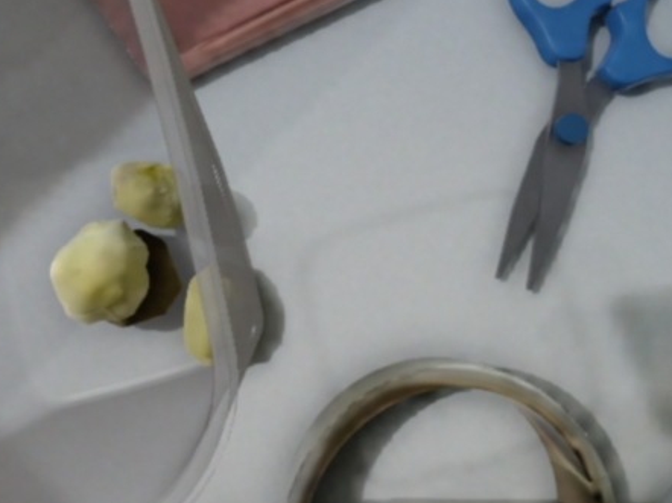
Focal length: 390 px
> What's the range from the camera to the point at (671, 60)? A rough figure will do.
6 inches
> Tell me the distance between the camera and the blue scissors @ (555, 164). A rough figure will do.
5 inches
> For the log: distance between the point at (316, 253) and the blue scissors @ (555, 164)? A rough figure will do.
3 inches
> Depth estimate for the point at (523, 29), please. A rough figure will do.
6 inches
